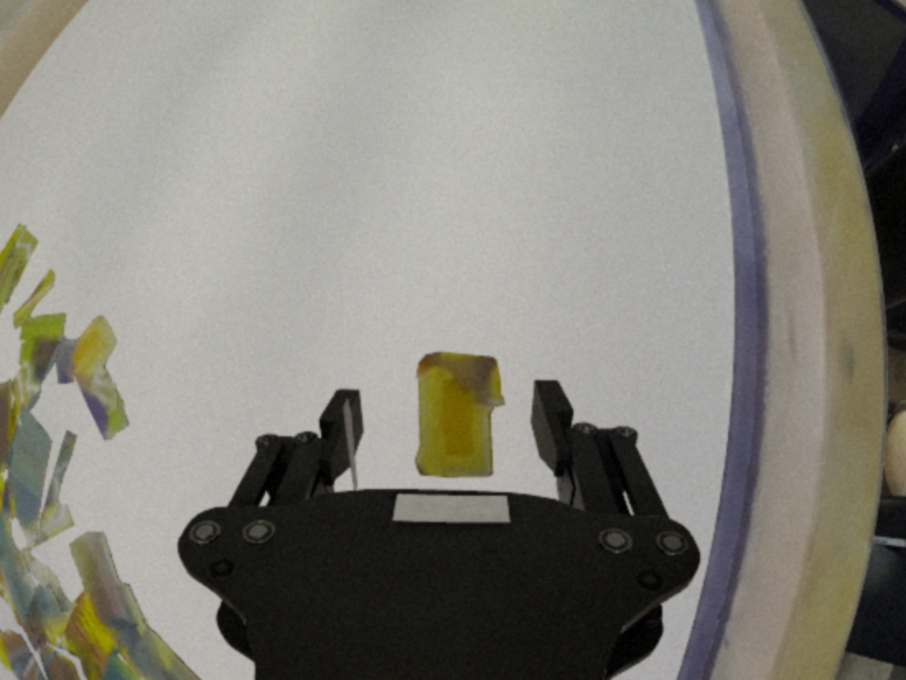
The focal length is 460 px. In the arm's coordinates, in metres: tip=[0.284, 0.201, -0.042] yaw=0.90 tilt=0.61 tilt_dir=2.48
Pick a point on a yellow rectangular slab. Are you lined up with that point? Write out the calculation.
Yellow rectangular slab: pixel (458, 422)
Going straight down, the gripper lands at: (447, 414)
Error right in the image ≈ 0.004 m
Error up in the image ≈ -0.003 m
Image right, in the arm's axes = (cos(yaw), sin(yaw)) = (cos(0.90), sin(0.90)) = (0.622, 0.783)
Image up, in the arm's axes = (-sin(yaw), cos(yaw)) = (-0.783, 0.622)
Move = error right × image right + error up × image up = 0.004 × (0.622, 0.783) + (-0.003) × (-0.783, 0.622) = (0.005, 0.001) m
Goal = tip + move = (0.284, 0.201) + (0.005, 0.001) = (0.289, 0.202) m
Length of the move = √(0.005² + 0.001²) = 0.005 m
Lined up (within 0.02 m)? 0.005 < 0.02, so yes
